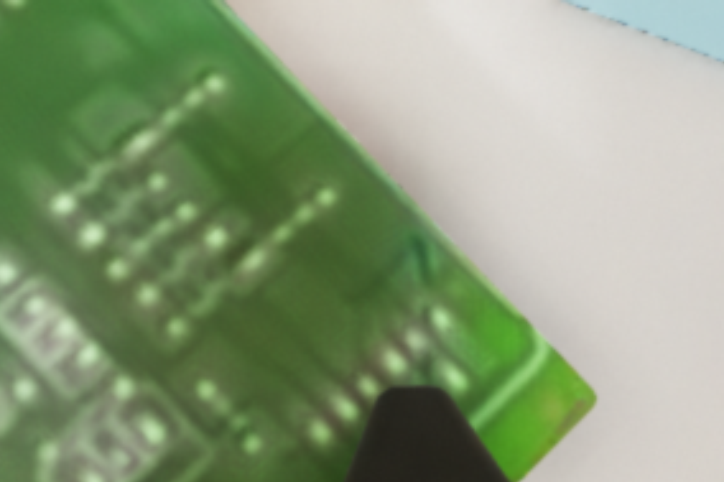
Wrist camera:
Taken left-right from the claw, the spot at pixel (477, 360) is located 6 mm right.
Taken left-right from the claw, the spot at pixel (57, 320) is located 27 mm left.
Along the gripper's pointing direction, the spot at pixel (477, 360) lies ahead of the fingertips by 15 mm.
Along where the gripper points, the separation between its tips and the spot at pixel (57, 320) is 13 mm.
